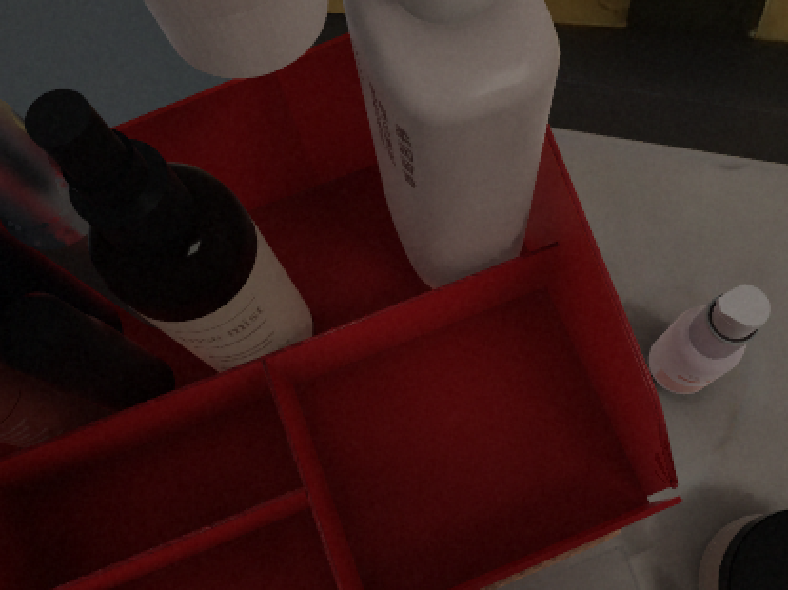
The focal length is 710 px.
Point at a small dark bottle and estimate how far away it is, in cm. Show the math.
Position in the image: (80, 372)
Edge pixels: (65, 393), (101, 321)
Span in the image = sqrt((101 - 65)^2 + (393 - 321)^2) = 80 px
Physical span ≈ 2.5 cm
Depth = focal length * physical span / span in the image = 710 * 2.5 / 80 = 22.2 cm
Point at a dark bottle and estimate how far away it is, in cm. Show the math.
Position in the image: (221, 282)
Edge pixels: (140, 315), (262, 234)
Span in the image = sqrt((262 - 140)^2 + (315 - 234)^2) = 146 px
Physical span ≈ 4.0 cm
Depth = focal length * physical span / span in the image = 710 * 4.0 / 146 = 19.5 cm
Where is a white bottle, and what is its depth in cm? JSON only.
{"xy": [452, 206], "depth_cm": 21.1}
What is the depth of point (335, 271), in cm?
29.5
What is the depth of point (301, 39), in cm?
15.4
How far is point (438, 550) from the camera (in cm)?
26.1
